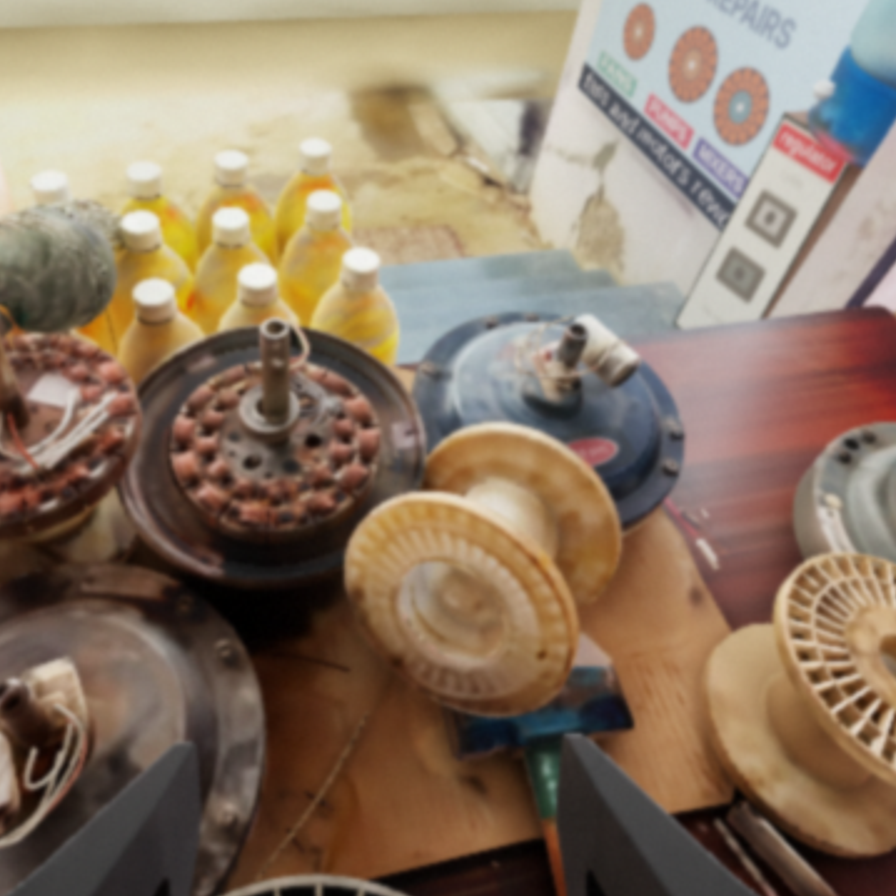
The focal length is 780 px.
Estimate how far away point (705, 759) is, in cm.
43.1
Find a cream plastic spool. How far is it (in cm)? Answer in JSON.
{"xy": [455, 572], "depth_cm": 41.0}
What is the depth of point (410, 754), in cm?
42.2
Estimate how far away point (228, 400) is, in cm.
46.8
